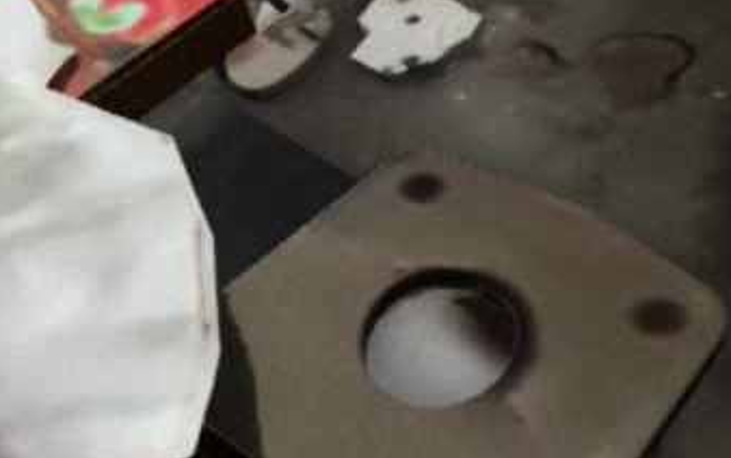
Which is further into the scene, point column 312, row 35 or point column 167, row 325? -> Point column 312, row 35 is further away.
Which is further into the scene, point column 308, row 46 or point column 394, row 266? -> Point column 308, row 46 is further away.
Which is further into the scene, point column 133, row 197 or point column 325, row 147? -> Point column 325, row 147 is further away.
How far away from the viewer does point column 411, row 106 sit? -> 79.4 cm.
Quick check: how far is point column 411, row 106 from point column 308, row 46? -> Straight line: 10.8 cm.
